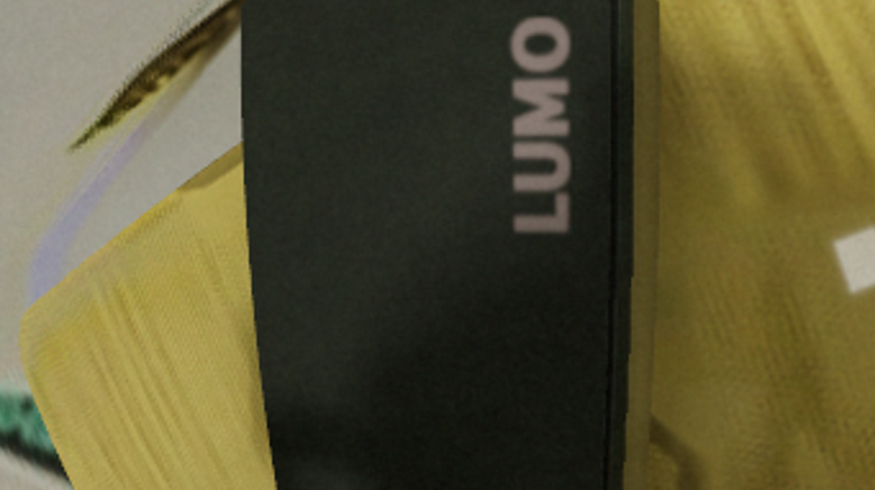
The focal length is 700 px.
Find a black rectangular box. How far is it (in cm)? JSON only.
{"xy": [404, 357], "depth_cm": 8.9}
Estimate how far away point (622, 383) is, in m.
0.087
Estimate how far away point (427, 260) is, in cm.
8.6
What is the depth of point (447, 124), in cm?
8.2
